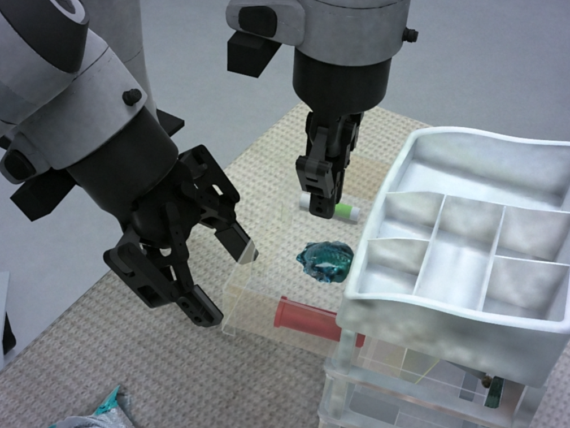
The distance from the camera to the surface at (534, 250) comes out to 63.5 cm.
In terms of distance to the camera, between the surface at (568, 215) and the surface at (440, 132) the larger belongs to the surface at (440, 132).
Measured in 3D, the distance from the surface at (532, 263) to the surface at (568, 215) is 6.1 cm.
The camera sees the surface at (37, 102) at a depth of 47.3 cm.
